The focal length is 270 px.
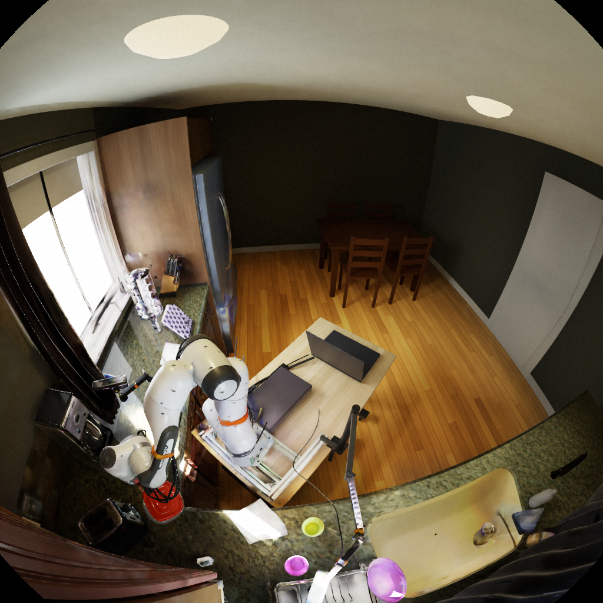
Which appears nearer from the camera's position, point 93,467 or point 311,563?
point 311,563

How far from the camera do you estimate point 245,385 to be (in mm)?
778

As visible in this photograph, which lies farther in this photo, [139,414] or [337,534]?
[139,414]

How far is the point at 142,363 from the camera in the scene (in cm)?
141.5

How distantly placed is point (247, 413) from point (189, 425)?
69.3cm

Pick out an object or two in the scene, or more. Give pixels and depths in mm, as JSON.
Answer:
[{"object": "white paper sheet", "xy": [262, 527], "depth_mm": 790}, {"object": "purple container", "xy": [388, 584], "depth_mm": 460}, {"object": "laptop", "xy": [360, 364], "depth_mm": 1330}, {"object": "purple patterned slab", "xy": [169, 318], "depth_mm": 1705}]

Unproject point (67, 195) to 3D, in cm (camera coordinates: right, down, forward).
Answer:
(-145.3, -66.0, 114.6)

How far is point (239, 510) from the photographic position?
841 mm

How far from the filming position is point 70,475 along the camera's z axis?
0.79m

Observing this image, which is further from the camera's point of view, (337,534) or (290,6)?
(337,534)

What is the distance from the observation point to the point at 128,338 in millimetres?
1565

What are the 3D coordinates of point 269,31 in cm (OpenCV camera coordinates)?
(-9.5, -81.4, 52.4)

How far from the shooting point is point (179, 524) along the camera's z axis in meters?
0.75

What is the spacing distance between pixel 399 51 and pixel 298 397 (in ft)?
5.26

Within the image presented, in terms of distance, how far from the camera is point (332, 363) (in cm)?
155.5

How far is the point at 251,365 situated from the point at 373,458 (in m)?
1.43

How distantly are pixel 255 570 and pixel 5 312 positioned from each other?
1.41 meters

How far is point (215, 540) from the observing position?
2.378ft
